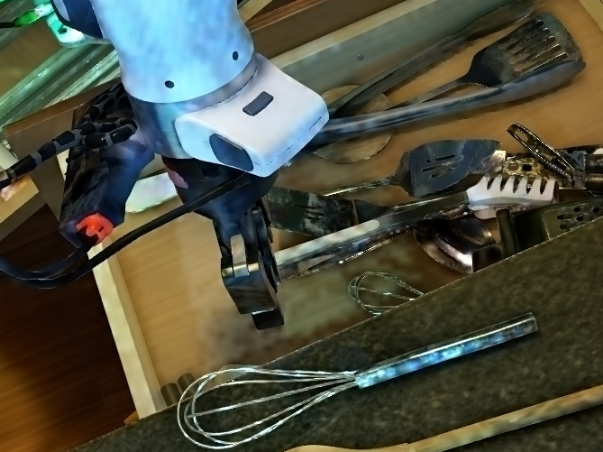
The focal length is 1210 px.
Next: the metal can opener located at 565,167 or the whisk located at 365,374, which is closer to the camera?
the whisk
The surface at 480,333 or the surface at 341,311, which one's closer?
the surface at 480,333
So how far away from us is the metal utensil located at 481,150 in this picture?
about 120.6 centimetres
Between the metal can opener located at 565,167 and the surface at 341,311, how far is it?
about 25.7 centimetres
